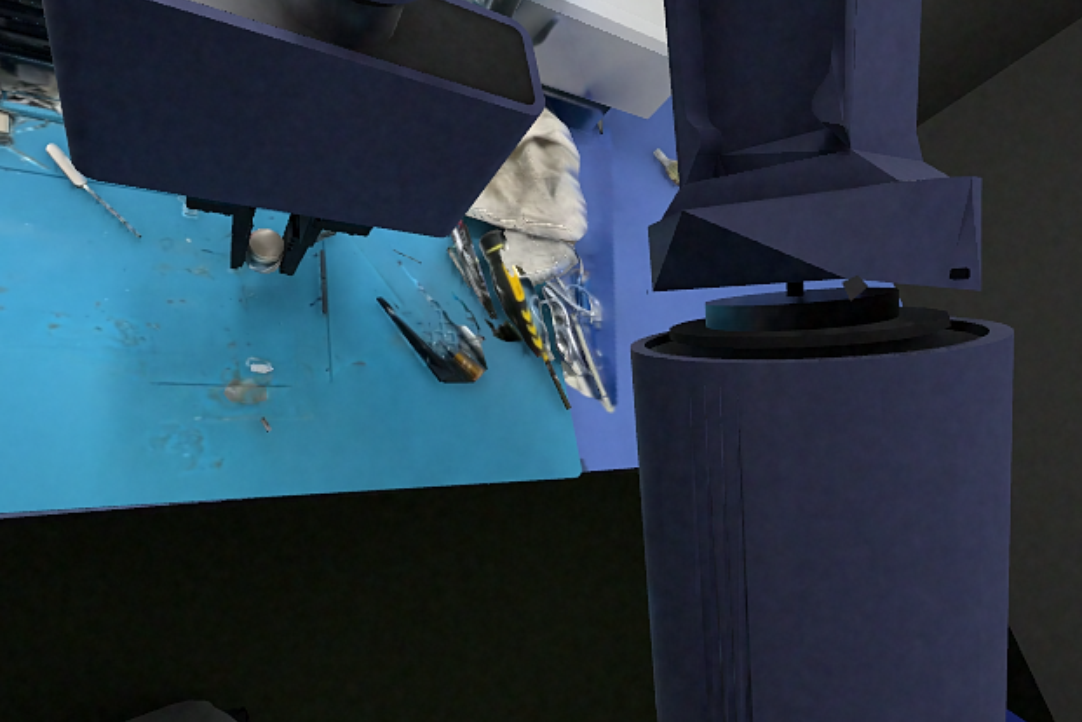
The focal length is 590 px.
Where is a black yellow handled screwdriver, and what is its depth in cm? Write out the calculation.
Pixel: (520, 302)
Edges: (488, 232), (569, 409)
Apparent span = sqrt((569 - 488)**2 + (409 - 232)**2) = 195 px
Physical span ~ 12.9 cm
Distance = focal length * physical span / apparent span = 590 * 12.9 / 195 = 39.0 cm
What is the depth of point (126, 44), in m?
0.16
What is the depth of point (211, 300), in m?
0.31
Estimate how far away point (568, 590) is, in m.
1.18
